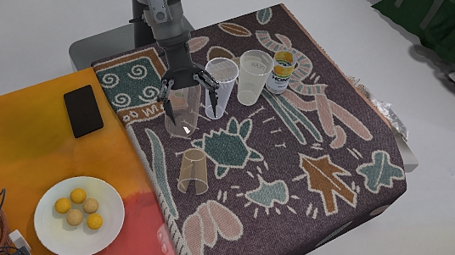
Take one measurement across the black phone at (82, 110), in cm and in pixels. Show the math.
True span ≈ 7.9 cm
Edge pixels: (68, 115), (97, 106)
Span in pixels = √((97 − 68)² + (115 − 106)²) = 30 px
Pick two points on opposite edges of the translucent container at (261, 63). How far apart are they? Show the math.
True span ≈ 15.3 cm
Edge pixels: (253, 104), (258, 49)
Span in pixels = √((258 − 253)² + (104 − 49)²) = 55 px
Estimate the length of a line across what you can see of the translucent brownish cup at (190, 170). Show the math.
True span ≈ 6.2 cm
Edge pixels: (180, 169), (207, 173)
Span in pixels = √((207 − 180)² + (173 − 169)²) = 27 px
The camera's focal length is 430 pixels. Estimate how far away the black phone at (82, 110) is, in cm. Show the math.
Depth = focal length × true span ÷ span in pixels = 430 × 7.9 ÷ 30 = 113.2 cm
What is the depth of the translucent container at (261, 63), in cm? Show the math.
Depth = focal length × true span ÷ span in pixels = 430 × 15.3 ÷ 55 = 119.6 cm
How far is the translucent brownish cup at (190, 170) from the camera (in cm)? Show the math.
Depth = focal length × true span ÷ span in pixels = 430 × 6.2 ÷ 27 = 98.7 cm
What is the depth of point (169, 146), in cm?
110.0
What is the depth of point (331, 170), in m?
1.068
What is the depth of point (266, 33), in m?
1.347
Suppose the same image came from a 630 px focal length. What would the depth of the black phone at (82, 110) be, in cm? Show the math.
Depth = focal length × true span ÷ span in pixels = 630 × 7.9 ÷ 30 = 165.9 cm
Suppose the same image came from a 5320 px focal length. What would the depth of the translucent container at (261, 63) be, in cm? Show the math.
Depth = focal length × true span ÷ span in pixels = 5320 × 15.3 ÷ 55 = 1479.9 cm
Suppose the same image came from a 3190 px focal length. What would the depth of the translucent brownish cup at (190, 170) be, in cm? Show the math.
Depth = focal length × true span ÷ span in pixels = 3190 × 6.2 ÷ 27 = 732.5 cm
